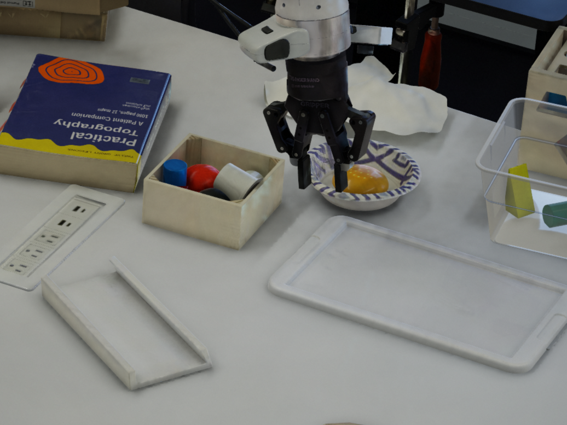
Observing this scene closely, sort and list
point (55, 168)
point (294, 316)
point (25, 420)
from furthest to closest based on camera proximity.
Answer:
1. point (55, 168)
2. point (294, 316)
3. point (25, 420)

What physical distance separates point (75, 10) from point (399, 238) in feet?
2.108

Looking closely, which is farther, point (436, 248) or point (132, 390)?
point (436, 248)

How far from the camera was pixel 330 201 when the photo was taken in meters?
3.541

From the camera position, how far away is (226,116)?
3726 millimetres

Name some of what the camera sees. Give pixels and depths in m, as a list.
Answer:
- white plastic container lid (491, 317): 3.343 m
- white power strip (78, 219): 3.480 m
- white tray (93, 313): 3.289 m
- blue book (40, 139): 3.554 m

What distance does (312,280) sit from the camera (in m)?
3.387

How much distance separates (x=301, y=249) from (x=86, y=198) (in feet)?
0.940

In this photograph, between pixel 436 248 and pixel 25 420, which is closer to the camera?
pixel 25 420

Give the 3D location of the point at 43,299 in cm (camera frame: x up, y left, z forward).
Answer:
(-10.2, 28.3, 332.2)

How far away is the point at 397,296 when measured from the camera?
11.054 ft

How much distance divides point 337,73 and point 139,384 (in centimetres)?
45.5

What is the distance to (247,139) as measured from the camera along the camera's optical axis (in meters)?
3.677

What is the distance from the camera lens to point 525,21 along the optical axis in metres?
3.710

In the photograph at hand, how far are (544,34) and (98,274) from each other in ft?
5.121

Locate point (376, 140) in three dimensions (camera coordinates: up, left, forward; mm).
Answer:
(95, -121, 3699)

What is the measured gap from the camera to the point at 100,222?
3.470 m

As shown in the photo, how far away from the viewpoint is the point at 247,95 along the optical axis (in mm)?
3778
